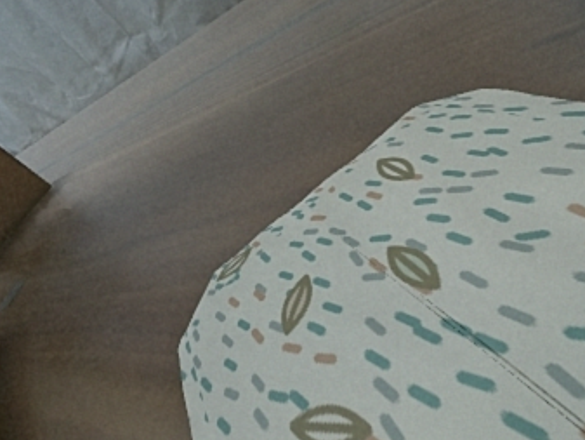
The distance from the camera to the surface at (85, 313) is 12.4 centimeters.
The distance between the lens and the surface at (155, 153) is 21.8 centimeters.
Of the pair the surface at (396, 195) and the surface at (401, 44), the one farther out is the surface at (401, 44).
